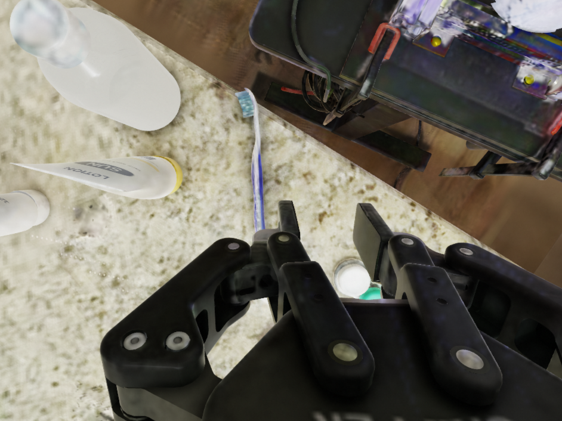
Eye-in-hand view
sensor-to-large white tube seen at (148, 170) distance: 23.5 cm
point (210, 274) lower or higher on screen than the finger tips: Lower
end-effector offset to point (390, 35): Right by 12.1 cm / up by 10.4 cm / forward by 30.0 cm
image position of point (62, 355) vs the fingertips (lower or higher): Lower
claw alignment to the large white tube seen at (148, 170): Left by 11.2 cm / up by 0.3 cm
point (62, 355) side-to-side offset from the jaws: Left by 23.8 cm
